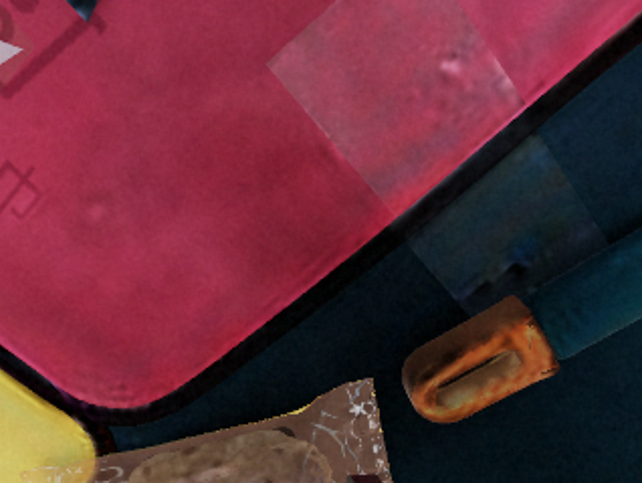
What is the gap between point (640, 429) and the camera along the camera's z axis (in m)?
0.272

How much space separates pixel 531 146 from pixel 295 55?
0.086 m

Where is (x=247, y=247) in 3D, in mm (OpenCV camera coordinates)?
(-28, 4, 209)

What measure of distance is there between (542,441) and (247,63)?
201 mm

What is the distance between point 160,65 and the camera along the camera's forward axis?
0.185m

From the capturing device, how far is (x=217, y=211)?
0.665 feet

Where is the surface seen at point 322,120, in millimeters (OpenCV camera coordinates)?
(-3, -37, 200)

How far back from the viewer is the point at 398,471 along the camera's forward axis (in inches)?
10.20

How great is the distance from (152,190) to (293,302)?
0.216 feet

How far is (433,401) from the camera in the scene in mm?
220

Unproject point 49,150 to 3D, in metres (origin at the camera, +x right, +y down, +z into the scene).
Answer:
(-0.091, -0.029, 0.185)

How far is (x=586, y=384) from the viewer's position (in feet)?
0.849

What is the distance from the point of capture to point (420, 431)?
0.831ft

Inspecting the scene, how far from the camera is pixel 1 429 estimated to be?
214 millimetres

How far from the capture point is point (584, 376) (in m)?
0.257
